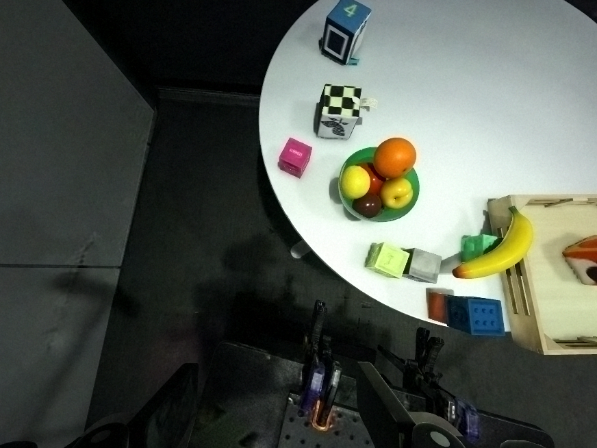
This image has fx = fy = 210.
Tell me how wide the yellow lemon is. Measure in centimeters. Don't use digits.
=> five centimetres
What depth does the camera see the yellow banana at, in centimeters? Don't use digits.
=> thirty-eight centimetres
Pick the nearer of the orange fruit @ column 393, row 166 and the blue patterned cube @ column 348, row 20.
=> the orange fruit
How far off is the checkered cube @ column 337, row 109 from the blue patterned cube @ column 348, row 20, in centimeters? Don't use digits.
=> twenty-three centimetres
